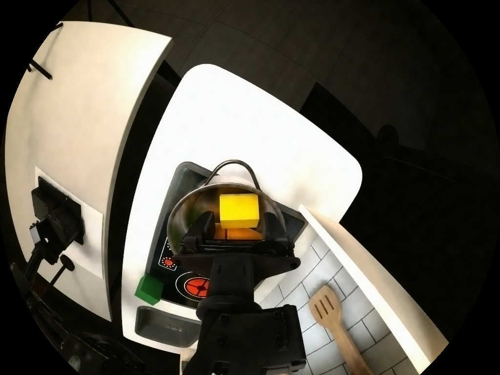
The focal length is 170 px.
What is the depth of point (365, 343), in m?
0.103
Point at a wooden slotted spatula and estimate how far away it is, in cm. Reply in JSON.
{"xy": [326, 313], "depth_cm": 15.2}
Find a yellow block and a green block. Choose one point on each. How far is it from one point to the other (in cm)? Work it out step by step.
Yellow block: at (247, 213), depth ≈ 17.6 cm
Green block: at (150, 295), depth ≈ 20.3 cm
Gap across the image ≈ 20.8 cm
Depth gap = 20.3 - 17.6 = 2.7 cm
Straight-line distance = √(gap across the image² + depth gap²) = √(20.8² + 2.7²) = 21.0 cm
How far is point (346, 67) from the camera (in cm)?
66.5
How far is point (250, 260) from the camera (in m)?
0.113
